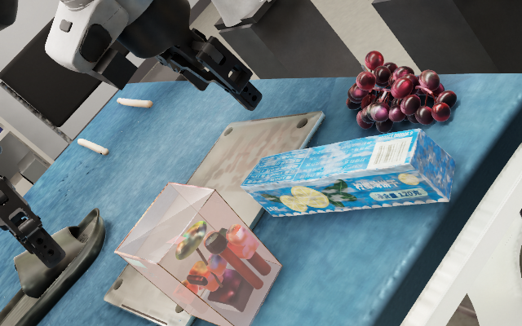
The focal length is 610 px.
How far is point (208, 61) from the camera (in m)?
0.562
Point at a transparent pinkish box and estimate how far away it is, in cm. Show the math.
Position in the image: (208, 275)
Endpoints: (148, 207), (263, 302)
Size in the image = sqrt((263 - 148)^2 + (302 - 207)^2) = 149 px
Actual size ≈ 13.8 cm
Depth = focal length * actual size / size in the image = 610 * 13.8 / 149 = 56.5 cm
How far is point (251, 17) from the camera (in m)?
1.164
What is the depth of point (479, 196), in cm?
50.7
